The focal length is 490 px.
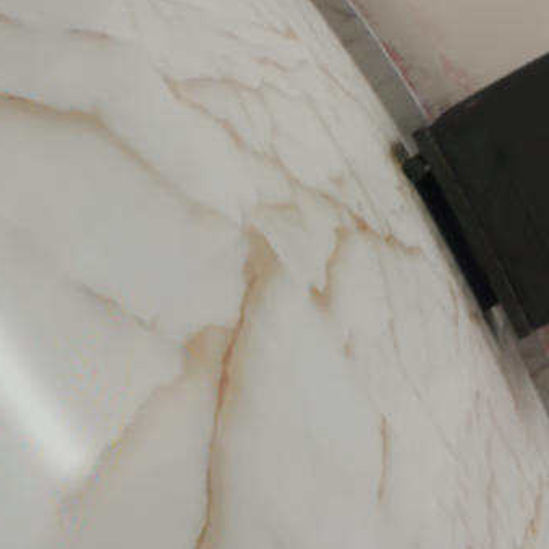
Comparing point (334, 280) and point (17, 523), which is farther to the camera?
point (334, 280)

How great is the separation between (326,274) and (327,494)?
21.1cm

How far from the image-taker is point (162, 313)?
0.249 metres

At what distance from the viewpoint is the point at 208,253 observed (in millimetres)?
308

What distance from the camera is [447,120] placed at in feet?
3.313

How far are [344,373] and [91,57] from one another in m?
0.302

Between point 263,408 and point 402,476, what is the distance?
0.583ft

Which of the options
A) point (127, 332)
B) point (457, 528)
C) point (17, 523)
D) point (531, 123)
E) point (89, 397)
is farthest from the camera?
point (531, 123)

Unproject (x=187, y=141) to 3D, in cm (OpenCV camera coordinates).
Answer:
(-6.5, -9.8, 35.0)

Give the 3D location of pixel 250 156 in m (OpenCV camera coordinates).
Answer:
(-0.022, -0.106, 0.430)

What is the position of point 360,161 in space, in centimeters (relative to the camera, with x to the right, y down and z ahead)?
(13.9, -18.5, 77.6)

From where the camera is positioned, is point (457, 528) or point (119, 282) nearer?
point (119, 282)

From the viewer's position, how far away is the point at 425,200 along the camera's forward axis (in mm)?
1126

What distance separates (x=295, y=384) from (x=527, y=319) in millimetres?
886

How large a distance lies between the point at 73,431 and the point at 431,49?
4.787 feet

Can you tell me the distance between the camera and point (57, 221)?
21.7cm

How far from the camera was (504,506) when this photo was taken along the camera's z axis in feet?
1.934

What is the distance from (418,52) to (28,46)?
1.334m

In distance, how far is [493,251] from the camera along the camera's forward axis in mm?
1015

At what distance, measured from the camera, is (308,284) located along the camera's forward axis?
404mm

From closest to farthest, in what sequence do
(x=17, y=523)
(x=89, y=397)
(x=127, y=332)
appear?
(x=17, y=523) → (x=89, y=397) → (x=127, y=332)

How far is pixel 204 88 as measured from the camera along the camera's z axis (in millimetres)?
420
